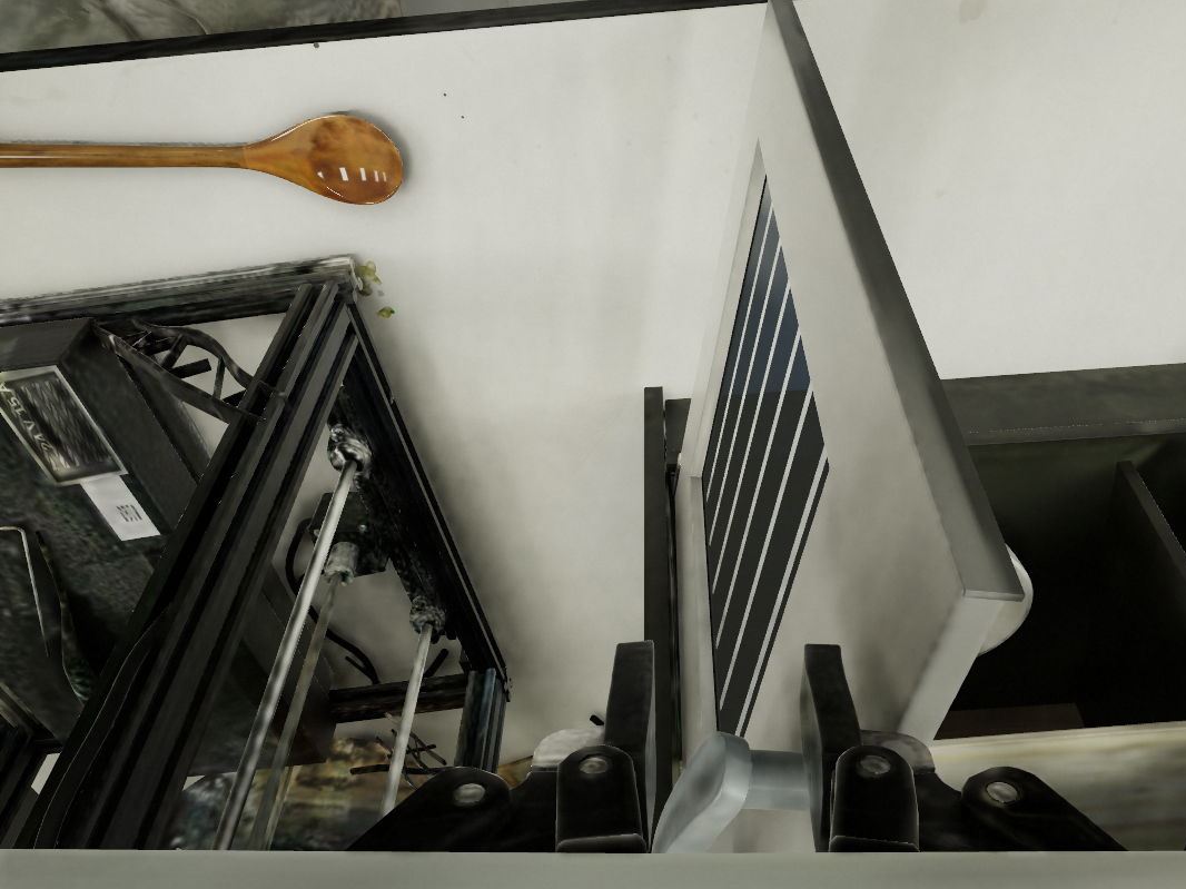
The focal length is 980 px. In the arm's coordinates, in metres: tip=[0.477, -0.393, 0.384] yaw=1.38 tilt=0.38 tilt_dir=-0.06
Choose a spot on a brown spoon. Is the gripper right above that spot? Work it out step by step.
Brown spoon: at (369, 171)
Spot straight below the gripper: (676, 40)
Offset right in the picture ≈ -0.168 m
Offset up in the picture ≈ -0.064 m
Picture right, in the arm's axes = (cos(yaw), sin(yaw)) = (cos(1.38), sin(1.38)) = (0.190, 0.982)
Picture up, in the arm's axes = (-sin(yaw), cos(yaw)) = (-0.982, 0.190)
Move = offset right · picture right + offset up · picture up = -0.168 · (0.190, 0.982) + (-0.064) · (-0.982, 0.190) = (0.031, -0.177) m
Goal = tip + move = (0.477, -0.393) + (0.031, -0.177) = (0.508, -0.570) m
Distance to move = √(0.031² + (-0.177)²) = 0.180 m
Lined up (within 0.02 m)? 0.180 ≥ 0.02, so no
